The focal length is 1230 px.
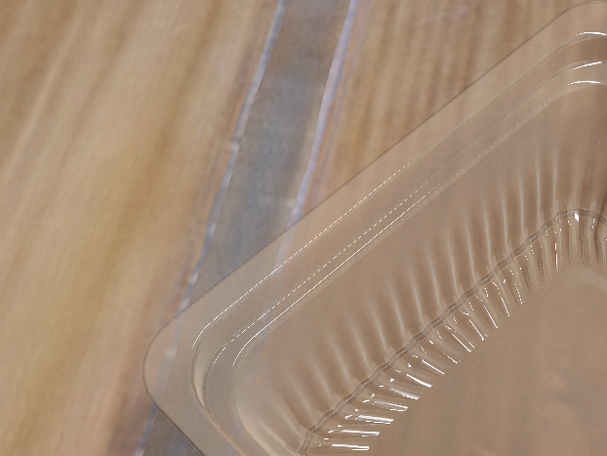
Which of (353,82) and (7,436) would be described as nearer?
(7,436)

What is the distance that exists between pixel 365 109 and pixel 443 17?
0.037 m

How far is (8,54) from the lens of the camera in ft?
1.052

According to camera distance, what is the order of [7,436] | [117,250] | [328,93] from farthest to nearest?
[328,93] > [117,250] > [7,436]

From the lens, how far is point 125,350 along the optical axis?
272 mm

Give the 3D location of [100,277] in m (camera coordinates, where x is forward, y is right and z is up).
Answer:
(0.282, -0.047, -0.011)

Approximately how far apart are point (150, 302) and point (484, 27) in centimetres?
11.5

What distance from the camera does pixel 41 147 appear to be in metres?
0.303

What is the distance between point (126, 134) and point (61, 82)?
0.081ft

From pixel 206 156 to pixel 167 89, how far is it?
2.4cm

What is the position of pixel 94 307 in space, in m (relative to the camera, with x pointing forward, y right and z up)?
(0.278, -0.048, -0.018)

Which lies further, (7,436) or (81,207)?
(81,207)

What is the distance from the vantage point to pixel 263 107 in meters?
0.308

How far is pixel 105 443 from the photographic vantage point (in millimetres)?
260

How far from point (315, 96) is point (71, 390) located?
97mm

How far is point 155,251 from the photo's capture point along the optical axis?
11.25 inches

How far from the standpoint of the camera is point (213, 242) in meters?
0.287

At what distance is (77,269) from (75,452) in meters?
0.045

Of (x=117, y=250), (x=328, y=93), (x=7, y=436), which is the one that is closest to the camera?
(x=7, y=436)

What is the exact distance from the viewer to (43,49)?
1.054 ft

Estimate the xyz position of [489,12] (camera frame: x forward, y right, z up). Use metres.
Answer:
(0.324, 0.049, 0.057)

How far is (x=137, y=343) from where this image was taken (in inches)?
10.74

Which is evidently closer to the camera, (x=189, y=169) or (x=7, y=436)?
(x=7, y=436)
